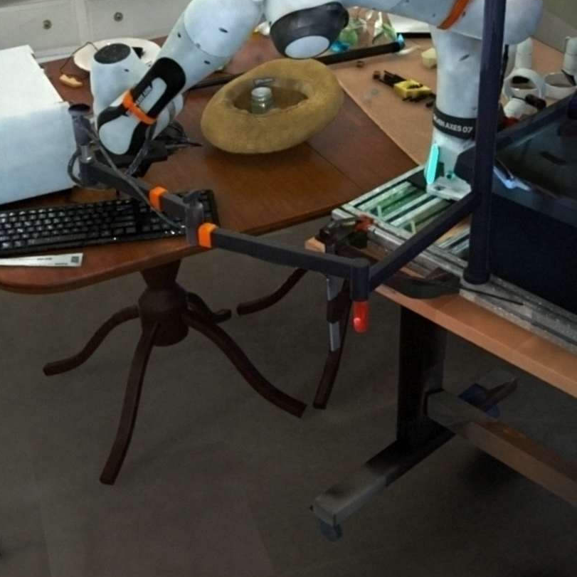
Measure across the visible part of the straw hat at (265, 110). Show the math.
Physical span ≈ 31.4 cm
Endpoints: (207, 140), (336, 76)
Span in pixels = √((336 − 207)² + (140 − 76)²) = 144 px
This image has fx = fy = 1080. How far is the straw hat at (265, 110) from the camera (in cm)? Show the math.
Depth = focal length × physical span / span in pixels = 1080 × 31.4 / 144 = 235.5 cm
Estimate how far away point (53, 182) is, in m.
2.167
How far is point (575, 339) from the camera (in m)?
1.566
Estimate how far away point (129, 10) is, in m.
3.898
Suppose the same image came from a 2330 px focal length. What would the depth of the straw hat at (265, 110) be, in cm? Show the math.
Depth = focal length × physical span / span in pixels = 2330 × 31.4 / 144 = 508.1 cm
